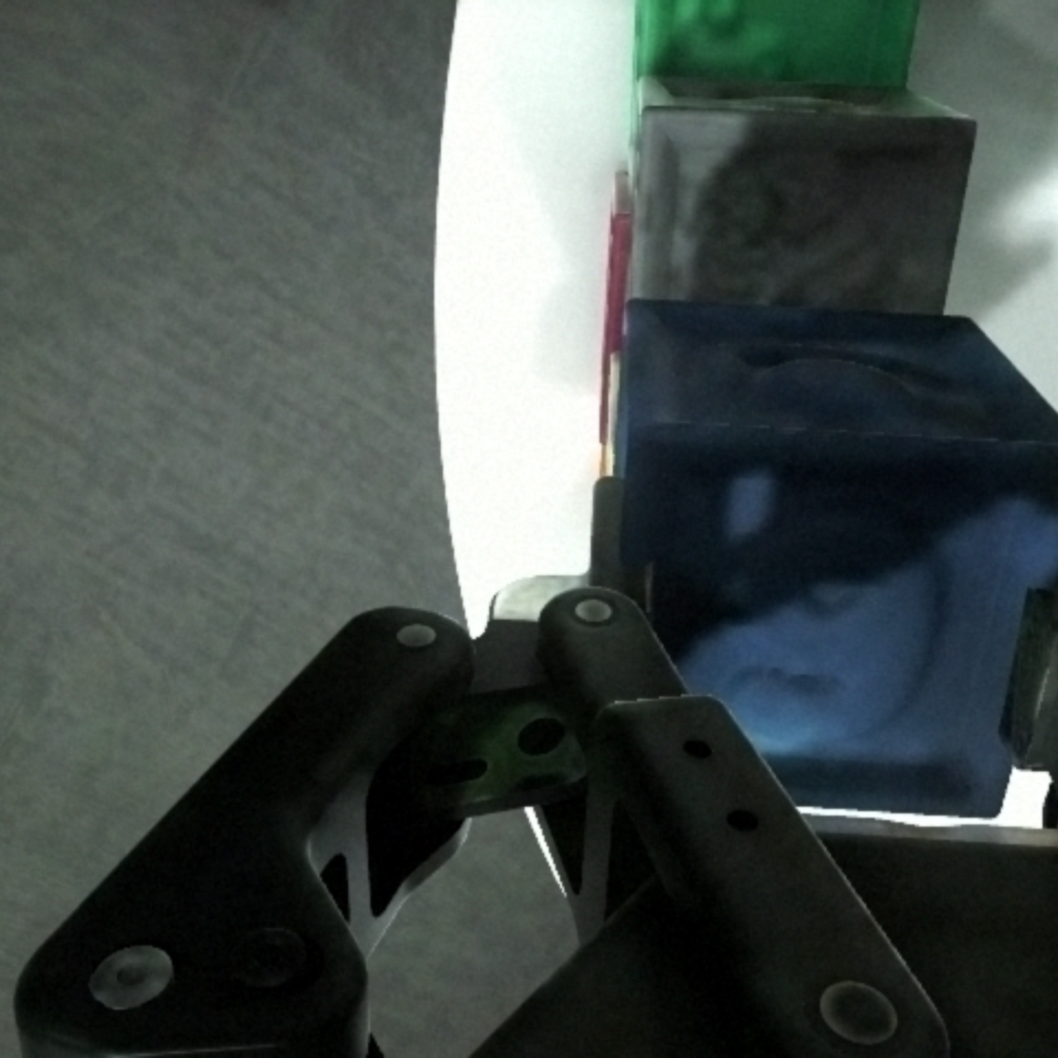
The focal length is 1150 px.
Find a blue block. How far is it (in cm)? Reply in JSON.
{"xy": [849, 505], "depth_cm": 13.8}
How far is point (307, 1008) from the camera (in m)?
0.08
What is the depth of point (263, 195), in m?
1.04
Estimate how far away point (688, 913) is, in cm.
8.5
